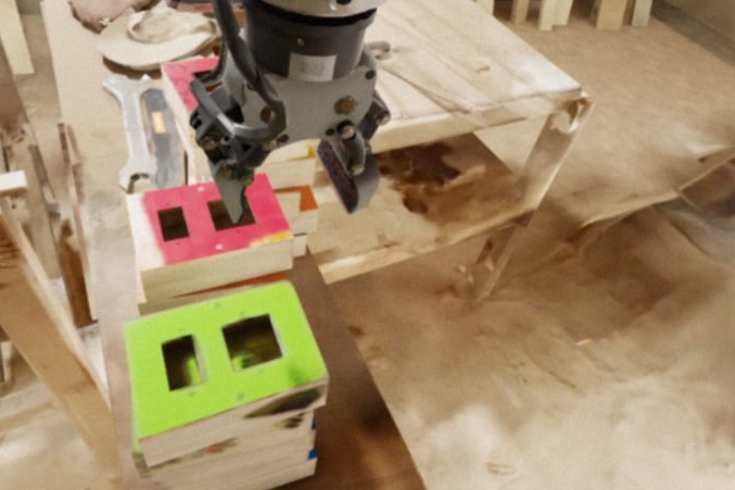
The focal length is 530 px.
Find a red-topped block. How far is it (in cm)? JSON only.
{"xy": [205, 234], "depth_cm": 40.4}
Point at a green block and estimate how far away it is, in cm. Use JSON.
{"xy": [246, 359], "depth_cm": 37.3}
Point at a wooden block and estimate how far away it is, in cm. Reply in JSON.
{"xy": [305, 467], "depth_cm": 45.2}
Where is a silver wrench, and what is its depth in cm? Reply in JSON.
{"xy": [112, 83], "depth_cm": 82.2}
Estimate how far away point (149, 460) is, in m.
0.31
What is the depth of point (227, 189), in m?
0.30
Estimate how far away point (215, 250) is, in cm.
39.4
